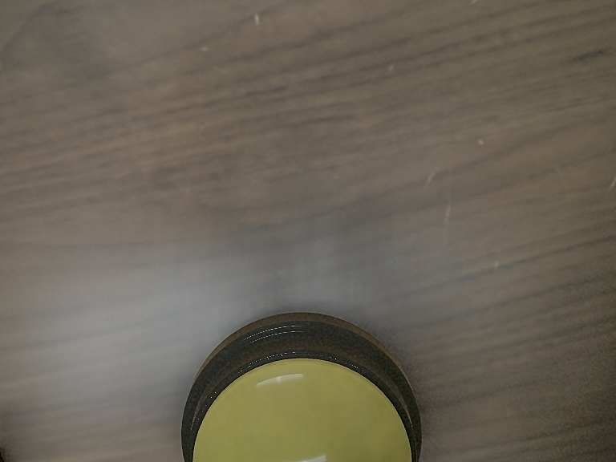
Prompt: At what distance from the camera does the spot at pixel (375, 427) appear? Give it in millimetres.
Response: around 149 millimetres

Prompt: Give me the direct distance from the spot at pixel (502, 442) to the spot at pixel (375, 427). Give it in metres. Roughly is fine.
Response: around 0.07 metres

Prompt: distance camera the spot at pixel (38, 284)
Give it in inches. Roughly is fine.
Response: around 7 inches

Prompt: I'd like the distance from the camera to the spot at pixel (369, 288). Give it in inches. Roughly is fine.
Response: around 7 inches

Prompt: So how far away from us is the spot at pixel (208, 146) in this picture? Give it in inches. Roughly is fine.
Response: around 7 inches

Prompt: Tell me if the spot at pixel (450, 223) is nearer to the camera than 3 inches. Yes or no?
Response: no

